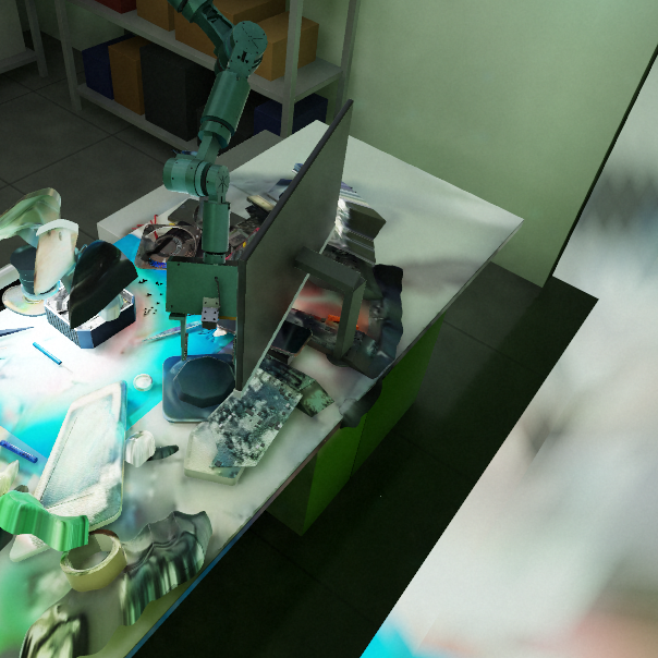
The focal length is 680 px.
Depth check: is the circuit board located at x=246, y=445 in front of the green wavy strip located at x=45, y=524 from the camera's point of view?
no
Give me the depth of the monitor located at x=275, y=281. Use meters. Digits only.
1.03
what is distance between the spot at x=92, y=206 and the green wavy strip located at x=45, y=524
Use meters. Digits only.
2.02
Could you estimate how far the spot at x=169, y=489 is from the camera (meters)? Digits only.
1.03
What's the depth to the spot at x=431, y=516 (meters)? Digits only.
1.93
